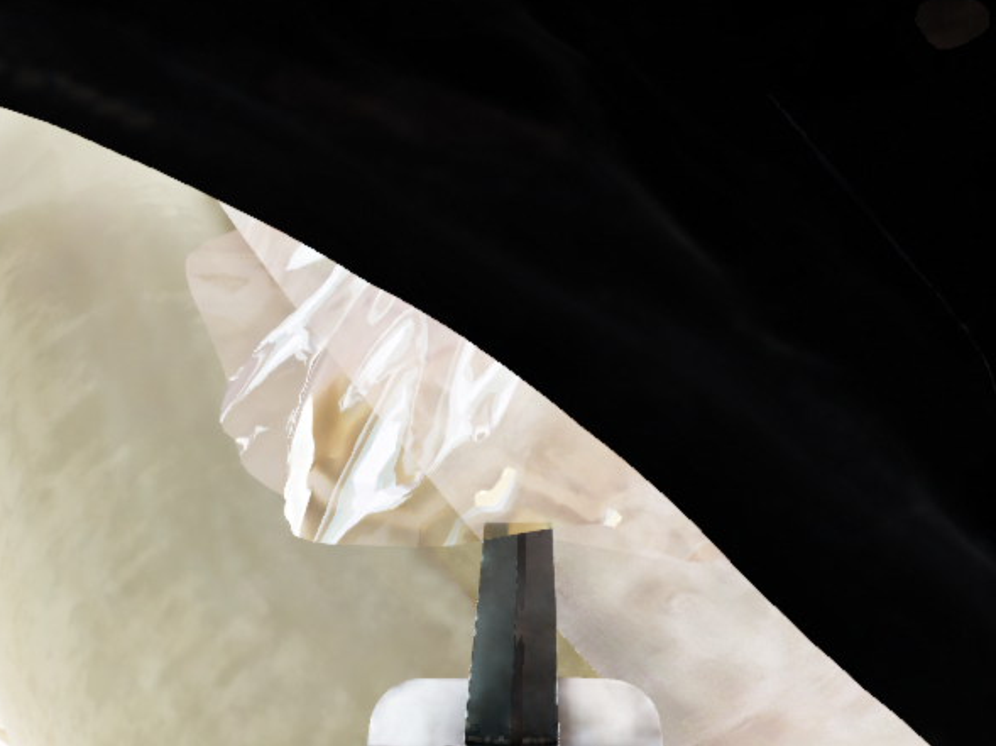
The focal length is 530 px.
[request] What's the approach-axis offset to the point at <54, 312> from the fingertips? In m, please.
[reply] The point at <54, 312> is 0.075 m ahead.
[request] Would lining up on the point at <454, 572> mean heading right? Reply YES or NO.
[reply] NO
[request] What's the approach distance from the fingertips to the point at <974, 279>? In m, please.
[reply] Estimated 0.013 m.
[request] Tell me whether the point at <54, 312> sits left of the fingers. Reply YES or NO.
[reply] YES
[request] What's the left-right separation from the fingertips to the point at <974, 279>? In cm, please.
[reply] 8.1 cm to the right, approximately.
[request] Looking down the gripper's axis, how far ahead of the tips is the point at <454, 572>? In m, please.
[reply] I'd say 0.105 m.
